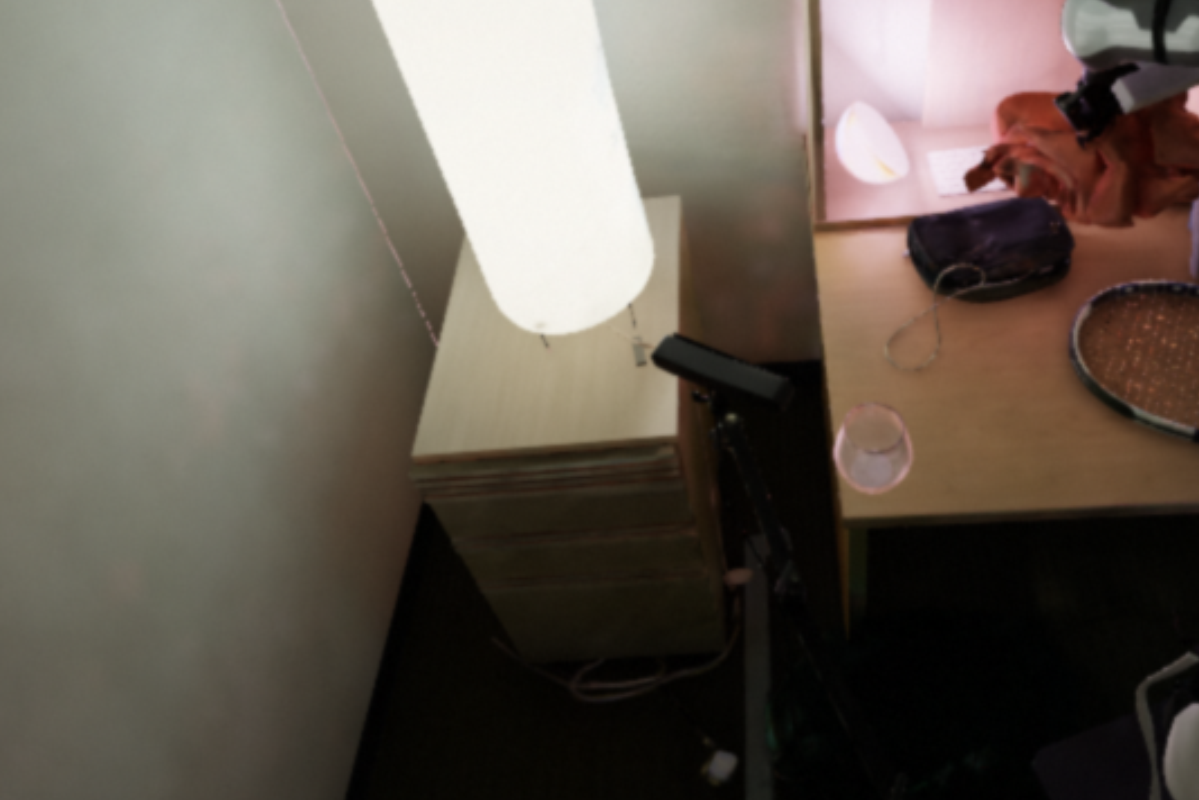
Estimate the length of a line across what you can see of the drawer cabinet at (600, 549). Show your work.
Physical size ≈ 40.6 cm
Opposite edges: (462, 561), (700, 541)
Size in pixels = √((700 - 462)² + (561 - 541)²) = 239 px
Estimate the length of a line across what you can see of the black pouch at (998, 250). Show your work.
Physical size ≈ 24.6 cm
Opposite edges: (914, 268), (1070, 235)
Size in pixels = √((1070 - 914)² + (268 - 235)²) = 159 px
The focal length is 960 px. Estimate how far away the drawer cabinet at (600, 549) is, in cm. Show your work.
Depth = focal length · physical size / size in pixels = 960 · 40.6 / 239 = 163.1 cm
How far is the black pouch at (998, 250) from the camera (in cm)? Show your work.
Depth = focal length · physical size / size in pixels = 960 · 24.6 / 159 = 148.5 cm
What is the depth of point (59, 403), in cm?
111.8
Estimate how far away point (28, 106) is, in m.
1.099
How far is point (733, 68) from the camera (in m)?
1.735
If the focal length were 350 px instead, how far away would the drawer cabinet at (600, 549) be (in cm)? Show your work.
Depth = focal length · physical size / size in pixels = 350 · 40.6 / 239 = 59.5 cm
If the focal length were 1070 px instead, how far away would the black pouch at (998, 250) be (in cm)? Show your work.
Depth = focal length · physical size / size in pixels = 1070 · 24.6 / 159 = 165.5 cm
